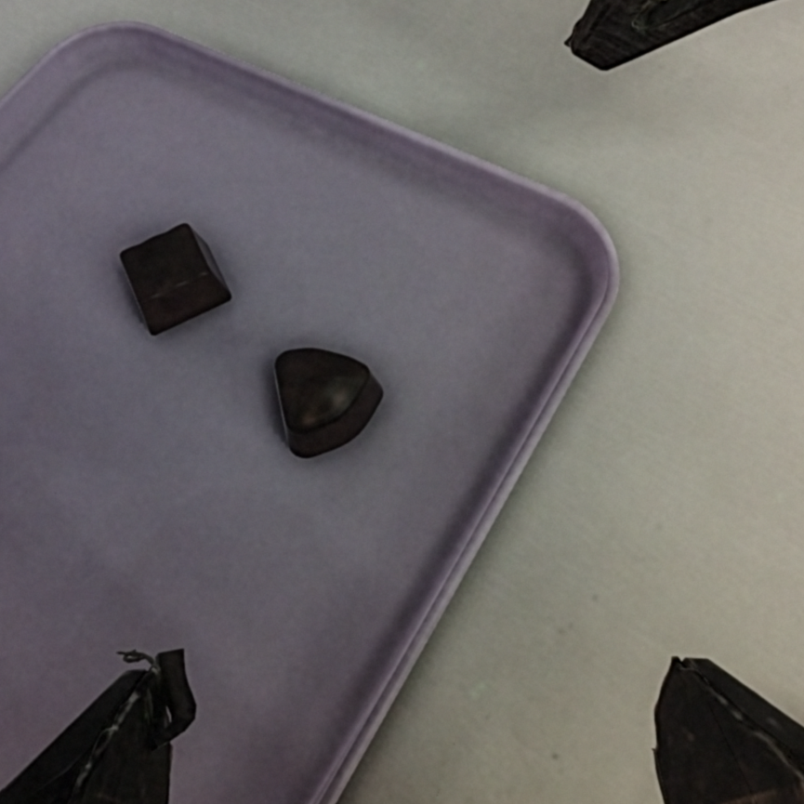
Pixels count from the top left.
For alignment with the dark domed chocolate at (324, 421), what lateral step should the arm take? Answer in millimetres. -> Left 16 millimeters.
I need to center on the spot at (3, 784). Shift left or right? -> Left.
wrist view, how much up or down to line the jaws with the spot at (3, 784)? Answer in millimetres. -> Down 100 millimeters.
you're the gripper. is the spot at (188, 323) less than 400 millimeters from your fingertips? -> Yes.
Would the dark domed chocolate at (324, 421) remain out ahead of the end effector after it moves 200 millimeters forward? -> No.
